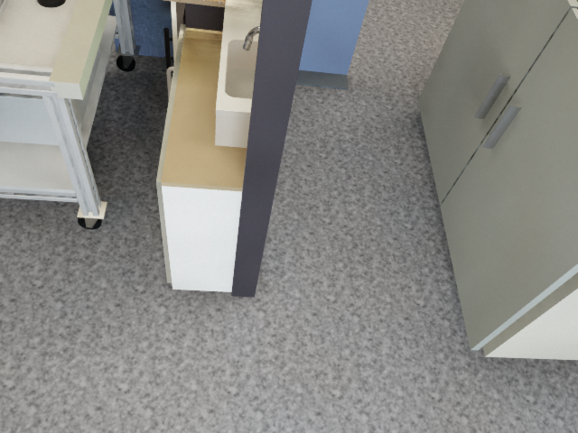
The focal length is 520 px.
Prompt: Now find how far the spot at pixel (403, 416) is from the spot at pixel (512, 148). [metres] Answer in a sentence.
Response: The Euclidean distance from the spot at pixel (512, 148) to the spot at pixel (403, 416) measures 0.67m.

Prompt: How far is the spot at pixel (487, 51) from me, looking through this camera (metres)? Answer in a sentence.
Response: Looking through the camera, the spot at pixel (487, 51) is about 1.32m away.

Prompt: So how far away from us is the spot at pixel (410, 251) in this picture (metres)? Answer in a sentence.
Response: The distance between the lens and the spot at pixel (410, 251) is 1.49m.

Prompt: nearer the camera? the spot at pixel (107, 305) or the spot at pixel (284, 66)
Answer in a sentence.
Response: In the comparison between the spot at pixel (107, 305) and the spot at pixel (284, 66), the closer to the camera is the spot at pixel (284, 66).

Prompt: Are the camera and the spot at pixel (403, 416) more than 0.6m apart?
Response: Yes

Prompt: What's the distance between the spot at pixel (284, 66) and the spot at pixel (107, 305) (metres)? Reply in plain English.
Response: Straight-line distance, the spot at pixel (284, 66) to the spot at pixel (107, 305): 0.83m.

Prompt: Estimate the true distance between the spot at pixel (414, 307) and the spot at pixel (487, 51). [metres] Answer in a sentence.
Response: The real-world distance between the spot at pixel (414, 307) and the spot at pixel (487, 51) is approximately 0.68m.

